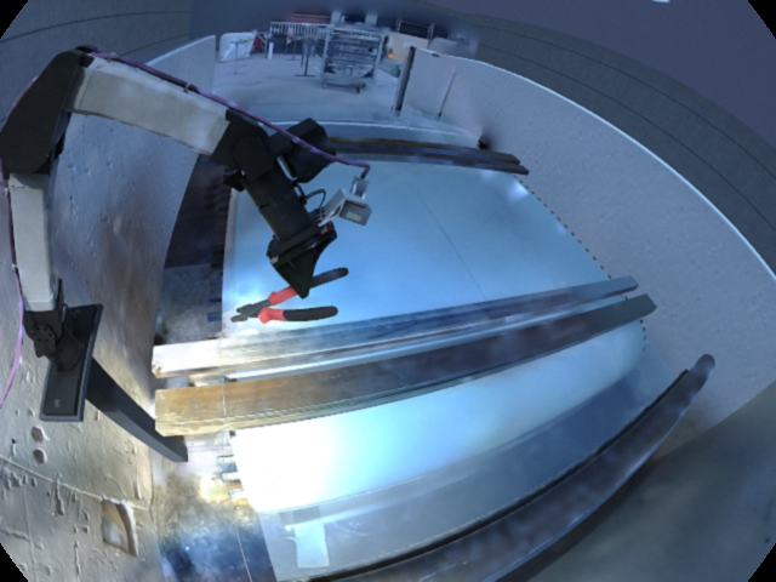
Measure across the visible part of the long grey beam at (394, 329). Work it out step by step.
True span ≈ 6.2 cm
Edges: (393, 315), (397, 345)
Span in the image = √((397 - 393)² + (345 - 315)²) = 30 px
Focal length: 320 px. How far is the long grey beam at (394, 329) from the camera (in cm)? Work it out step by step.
Depth = focal length × true span / span in the image = 320 × 6.2 / 30 = 66.1 cm
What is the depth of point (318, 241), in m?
0.42
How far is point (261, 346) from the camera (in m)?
0.54
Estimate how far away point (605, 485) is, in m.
0.38
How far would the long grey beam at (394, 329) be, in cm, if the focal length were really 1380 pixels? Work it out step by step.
Depth = focal length × true span / span in the image = 1380 × 6.2 / 30 = 285.2 cm
